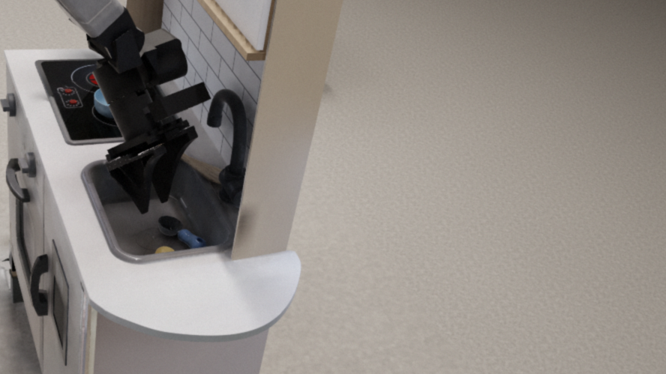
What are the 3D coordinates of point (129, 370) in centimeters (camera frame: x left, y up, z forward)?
(27.7, -24.9, 108.8)

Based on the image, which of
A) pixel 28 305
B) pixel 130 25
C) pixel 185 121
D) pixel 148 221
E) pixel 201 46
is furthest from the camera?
pixel 28 305

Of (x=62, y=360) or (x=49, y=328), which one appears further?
(x=49, y=328)

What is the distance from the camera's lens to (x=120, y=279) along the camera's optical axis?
0.993 m

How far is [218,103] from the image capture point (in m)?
1.195

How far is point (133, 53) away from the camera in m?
1.043

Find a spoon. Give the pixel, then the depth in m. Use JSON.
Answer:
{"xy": [195, 242], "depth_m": 1.147}

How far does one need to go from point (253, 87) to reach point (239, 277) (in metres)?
0.275

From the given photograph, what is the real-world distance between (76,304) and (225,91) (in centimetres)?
36.1

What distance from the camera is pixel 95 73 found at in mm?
1077

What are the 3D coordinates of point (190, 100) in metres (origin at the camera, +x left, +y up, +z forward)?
(0.187, 0.113, 1.056)

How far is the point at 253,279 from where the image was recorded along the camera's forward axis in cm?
104.6

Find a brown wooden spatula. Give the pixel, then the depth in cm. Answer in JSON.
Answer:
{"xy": [205, 167], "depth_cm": 122.4}

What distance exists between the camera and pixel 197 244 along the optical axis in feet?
3.757

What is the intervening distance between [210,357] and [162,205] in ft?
0.812

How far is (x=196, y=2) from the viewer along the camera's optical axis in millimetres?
1305

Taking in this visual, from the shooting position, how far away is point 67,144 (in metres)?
1.214

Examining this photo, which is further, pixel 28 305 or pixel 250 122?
pixel 28 305

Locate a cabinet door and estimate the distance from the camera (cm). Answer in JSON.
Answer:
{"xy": [61, 345], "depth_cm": 116.4}

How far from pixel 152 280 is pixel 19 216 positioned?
0.630 meters

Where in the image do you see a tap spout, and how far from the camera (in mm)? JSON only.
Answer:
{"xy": [220, 101], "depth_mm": 1183}
